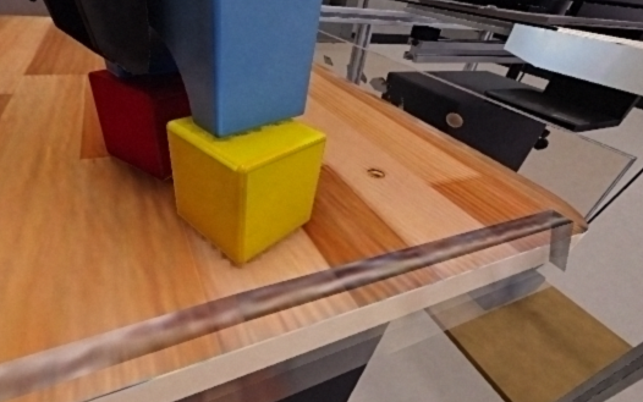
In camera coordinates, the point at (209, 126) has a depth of 7.0 cm.
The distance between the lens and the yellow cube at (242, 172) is 6.4 cm.
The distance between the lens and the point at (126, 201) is 9.3 cm.
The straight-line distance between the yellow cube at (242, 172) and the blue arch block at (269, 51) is 2.7 cm.
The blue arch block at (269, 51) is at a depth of 6.9 cm.
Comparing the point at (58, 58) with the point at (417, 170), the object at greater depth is the point at (58, 58).
